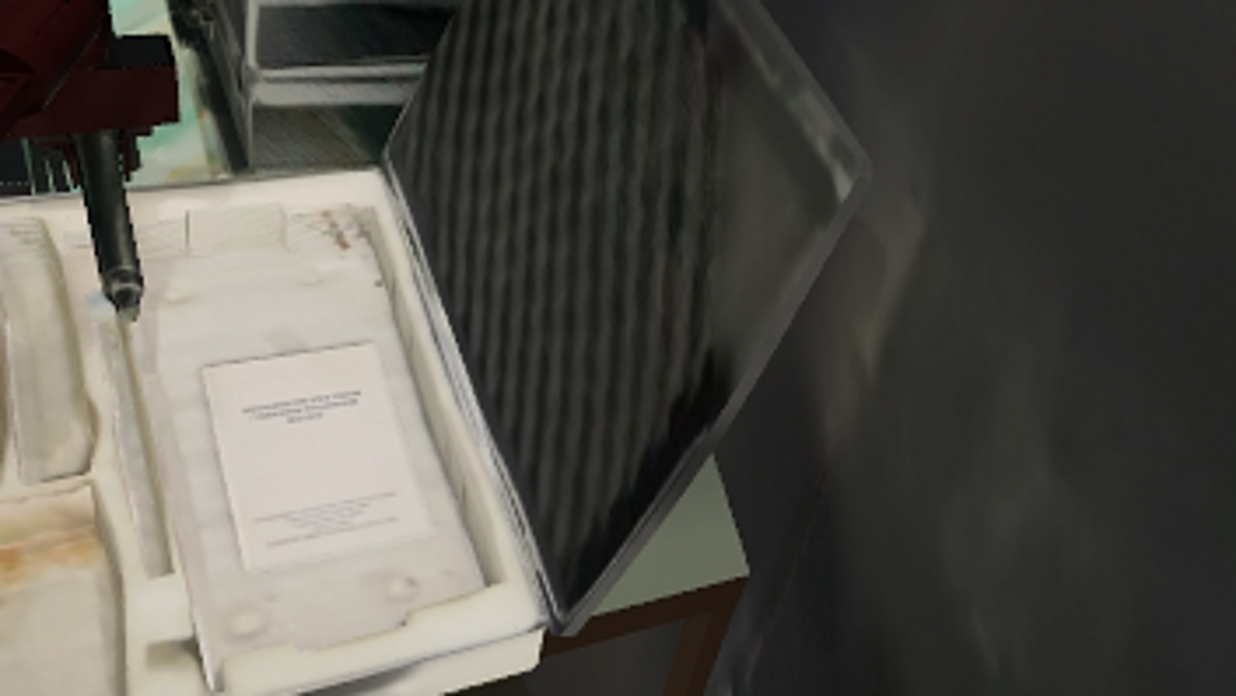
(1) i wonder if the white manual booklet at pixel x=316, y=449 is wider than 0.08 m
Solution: Yep
